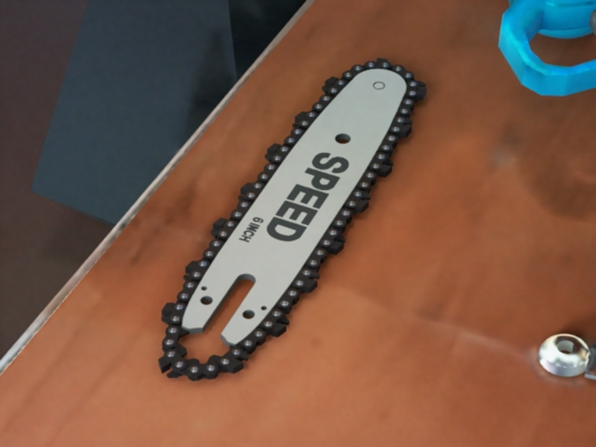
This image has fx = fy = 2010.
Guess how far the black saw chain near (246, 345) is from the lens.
It's 74.3 cm away.
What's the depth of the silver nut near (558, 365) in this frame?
That's 73.5 cm.
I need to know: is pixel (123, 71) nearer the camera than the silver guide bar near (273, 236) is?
nope
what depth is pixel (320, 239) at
I'd say 78.5 cm.
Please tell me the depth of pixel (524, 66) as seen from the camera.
Estimated at 77.9 cm.
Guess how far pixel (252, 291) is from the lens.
It's 76.4 cm away.
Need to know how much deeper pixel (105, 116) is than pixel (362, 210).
134.4 cm more distance.
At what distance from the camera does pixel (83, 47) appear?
It's about 218.8 cm away.
